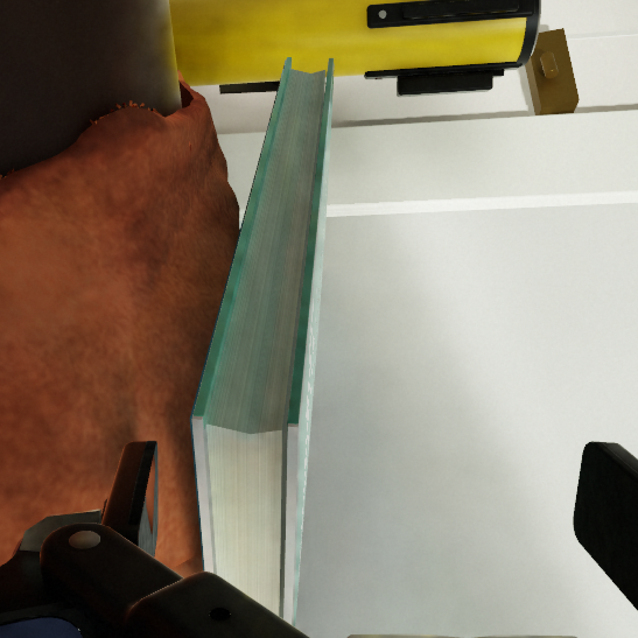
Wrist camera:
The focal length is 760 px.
Find which of the surface at (561,448) and the teal book @ (268,313) lies farther from the camera. Reply in plain English.
The surface at (561,448) is the more distant one.

Using depth, how far is the surface at (632,194) from the barrier stanchion post @ (392,26)? Reply in plain English.
Estimated: 55cm.

What depth would a depth sensor at the camera report for the barrier stanchion post @ (392,26)? Reply in plain English.
Estimated at 52cm.

Please tell me whether the surface at (632,194) or the surface at (138,258) is farther from the camera. Reply in plain English.
The surface at (632,194) lies farther out.

Looking at this photo, is the surface at (137,351) or the surface at (366,427) farther from where the picture was taken? Reply in plain English.
The surface at (366,427), I'd say.

Which of the surface at (607,493) and the surface at (370,254) is the camera farther from? Reply in plain English.
I think the surface at (370,254).

how far between the surface at (607,493) and the surface at (370,254)
Reply in plain English.
Best guess: 82cm.

How much distance lies between the teal book @ (268,313) and the surface at (561,448), point to point? Reply in plain English.
I get 74cm.

